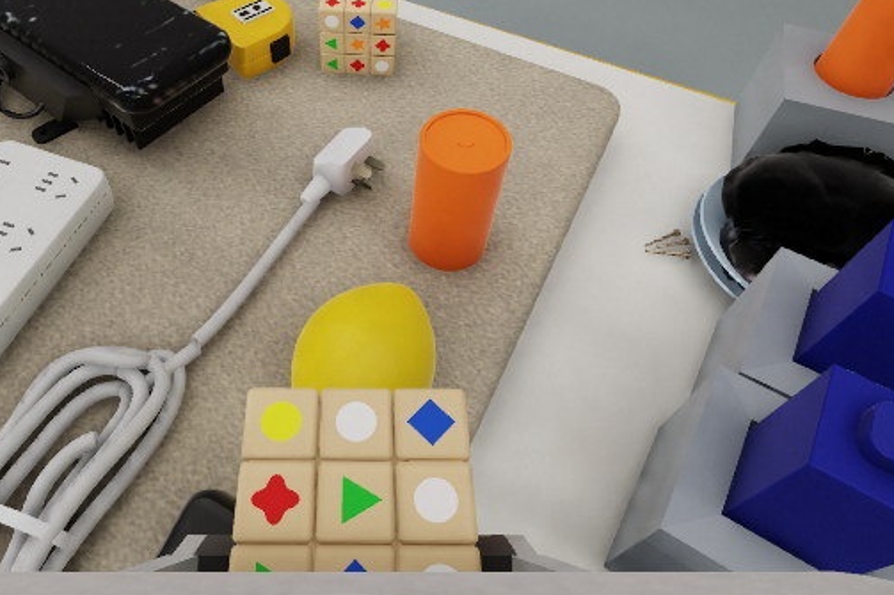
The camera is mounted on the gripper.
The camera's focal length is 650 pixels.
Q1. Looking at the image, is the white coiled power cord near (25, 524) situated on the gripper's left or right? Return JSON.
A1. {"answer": "left"}

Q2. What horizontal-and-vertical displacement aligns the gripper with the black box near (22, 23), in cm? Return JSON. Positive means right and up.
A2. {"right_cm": -22.8, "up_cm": 25.9}

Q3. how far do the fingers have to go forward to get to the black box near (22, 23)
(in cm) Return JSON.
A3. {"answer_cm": 24.7}

